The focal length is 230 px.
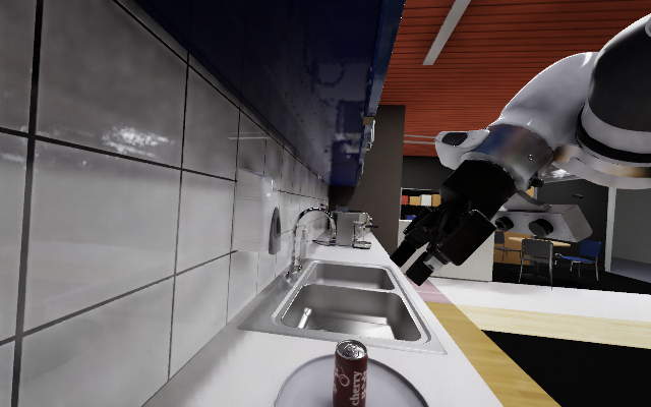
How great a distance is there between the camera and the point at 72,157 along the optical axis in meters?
0.261

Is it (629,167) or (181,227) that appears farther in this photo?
(181,227)

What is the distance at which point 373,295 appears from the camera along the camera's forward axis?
3.184ft

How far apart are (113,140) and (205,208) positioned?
0.225 meters

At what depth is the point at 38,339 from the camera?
0.241 meters

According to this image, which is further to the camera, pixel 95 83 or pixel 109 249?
pixel 109 249

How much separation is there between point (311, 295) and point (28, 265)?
87.6 centimetres

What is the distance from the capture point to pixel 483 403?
1.386ft

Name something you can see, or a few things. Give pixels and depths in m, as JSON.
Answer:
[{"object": "soda can", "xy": [347, 350], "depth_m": 0.387}, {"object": "grey wall fixture", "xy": [276, 219], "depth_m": 0.670}]

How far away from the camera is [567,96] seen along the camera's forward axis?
25.8 centimetres

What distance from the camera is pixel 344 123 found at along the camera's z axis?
29.62 inches

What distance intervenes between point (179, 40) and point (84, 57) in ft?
0.573

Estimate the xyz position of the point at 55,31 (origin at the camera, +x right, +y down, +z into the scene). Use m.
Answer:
(-0.288, -0.184, 0.241)

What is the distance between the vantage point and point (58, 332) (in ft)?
0.845

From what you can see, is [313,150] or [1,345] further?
[313,150]

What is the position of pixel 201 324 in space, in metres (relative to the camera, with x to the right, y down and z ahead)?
(-0.284, 0.277, 0.519)

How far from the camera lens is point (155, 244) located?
0.379 m

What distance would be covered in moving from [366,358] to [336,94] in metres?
0.560
